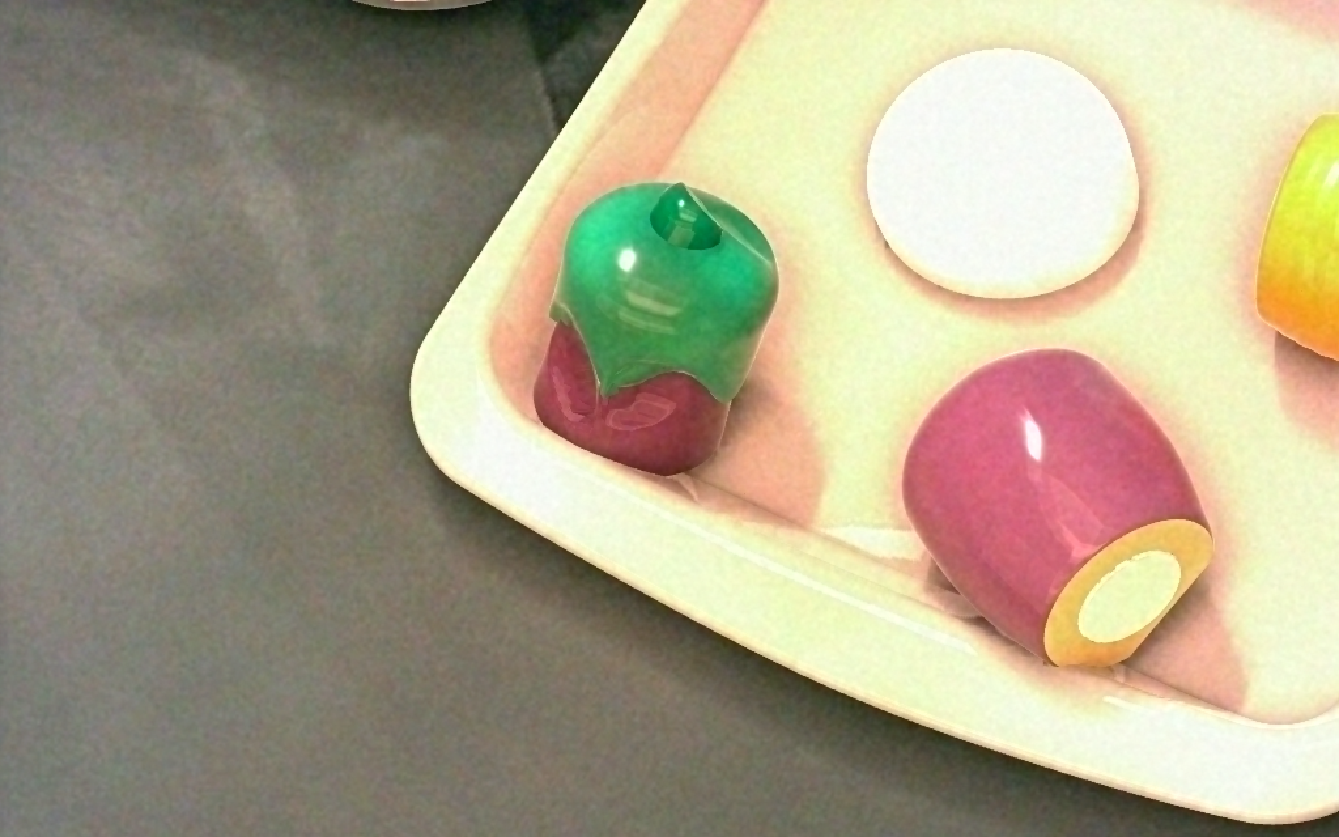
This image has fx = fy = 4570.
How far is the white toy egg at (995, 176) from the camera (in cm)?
64.0
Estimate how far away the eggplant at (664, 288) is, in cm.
63.2
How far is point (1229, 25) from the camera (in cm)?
67.3
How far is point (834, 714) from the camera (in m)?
0.61
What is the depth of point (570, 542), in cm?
61.9
